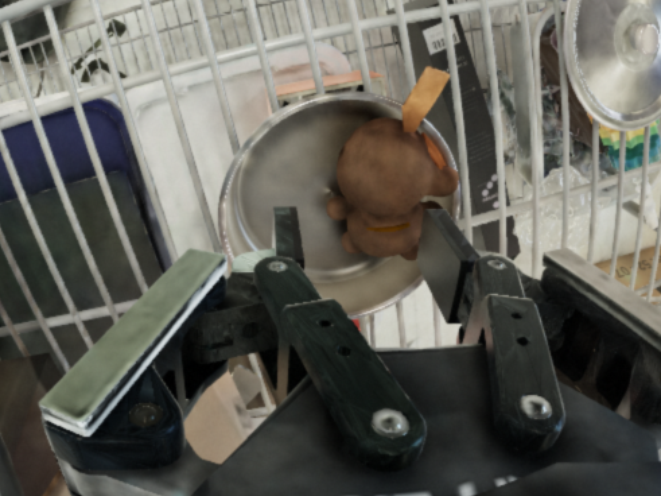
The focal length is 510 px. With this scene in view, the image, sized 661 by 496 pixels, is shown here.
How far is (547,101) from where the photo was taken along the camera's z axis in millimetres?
781

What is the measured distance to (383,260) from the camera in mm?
242

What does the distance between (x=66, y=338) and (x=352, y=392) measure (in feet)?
2.30

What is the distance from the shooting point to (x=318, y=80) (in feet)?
0.66

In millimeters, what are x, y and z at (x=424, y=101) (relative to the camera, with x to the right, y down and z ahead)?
(35, -52, 177)

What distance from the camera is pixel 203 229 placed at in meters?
0.68

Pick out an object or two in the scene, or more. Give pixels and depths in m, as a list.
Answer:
- metal lid [633, 76]: 0.224 m
- brown plush [370, 175]: 0.190 m

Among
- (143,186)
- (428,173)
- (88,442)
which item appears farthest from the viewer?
(143,186)

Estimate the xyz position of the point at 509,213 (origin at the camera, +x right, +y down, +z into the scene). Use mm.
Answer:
(93, -16, 254)

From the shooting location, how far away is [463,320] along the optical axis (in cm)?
14.0

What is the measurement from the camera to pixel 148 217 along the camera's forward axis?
0.61m

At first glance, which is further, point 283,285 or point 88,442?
point 283,285

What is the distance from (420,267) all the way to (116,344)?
113 millimetres

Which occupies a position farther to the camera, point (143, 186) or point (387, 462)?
point (143, 186)

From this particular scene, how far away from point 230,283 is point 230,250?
0.07 metres

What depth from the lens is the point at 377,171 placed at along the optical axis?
0.619ft

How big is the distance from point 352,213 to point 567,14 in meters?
0.14

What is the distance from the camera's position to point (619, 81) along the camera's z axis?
0.736ft
